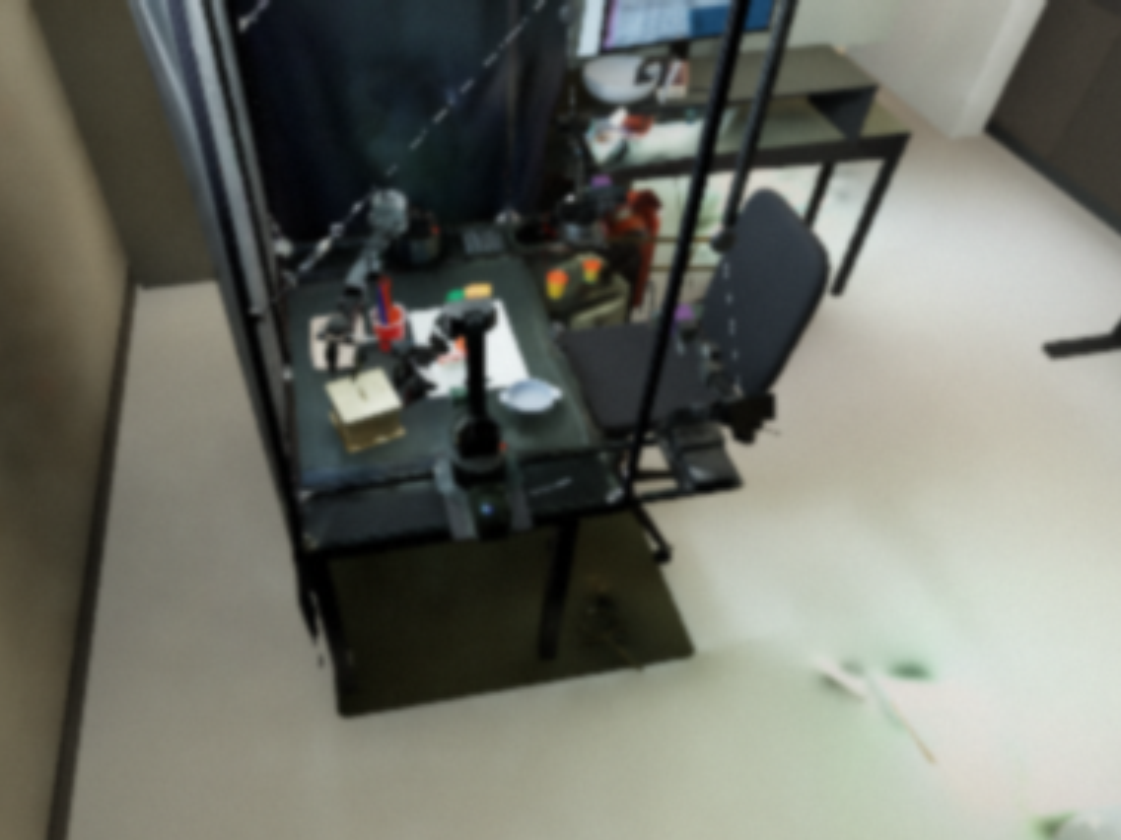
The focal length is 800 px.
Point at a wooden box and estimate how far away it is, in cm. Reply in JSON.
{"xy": [365, 406], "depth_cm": 194.1}
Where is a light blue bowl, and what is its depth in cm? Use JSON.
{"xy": [527, 397], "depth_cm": 210.5}
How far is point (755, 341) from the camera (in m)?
2.228
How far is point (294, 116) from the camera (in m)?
2.271
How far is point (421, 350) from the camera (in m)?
1.925
